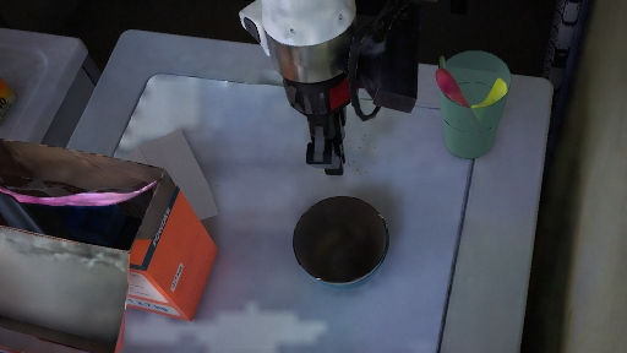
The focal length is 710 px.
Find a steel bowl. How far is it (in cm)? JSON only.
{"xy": [332, 253], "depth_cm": 91.8}
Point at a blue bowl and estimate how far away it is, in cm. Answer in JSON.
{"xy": [331, 286], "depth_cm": 85.5}
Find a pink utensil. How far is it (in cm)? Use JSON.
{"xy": [441, 76], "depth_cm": 86.5}
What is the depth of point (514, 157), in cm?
96.2
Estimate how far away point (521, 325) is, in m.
0.850
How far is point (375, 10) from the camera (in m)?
1.338
